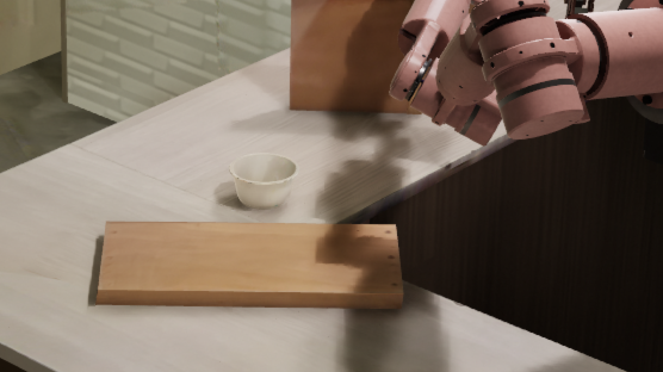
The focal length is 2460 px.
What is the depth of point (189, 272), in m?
2.967
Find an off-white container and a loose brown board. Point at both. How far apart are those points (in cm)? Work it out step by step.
Off-white container: pixel (251, 180), depth ≈ 322.4 cm
Loose brown board: pixel (323, 254), depth ≈ 301.5 cm
Offset across the image ≈ 12.0 cm
Depth offset = 322.4 - 301.5 = 20.9 cm
Total distance = √(offset across the image² + depth offset²) = √(12.0² + 20.9²) = 24.1 cm
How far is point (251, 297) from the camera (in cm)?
292.7
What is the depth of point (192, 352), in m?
2.833
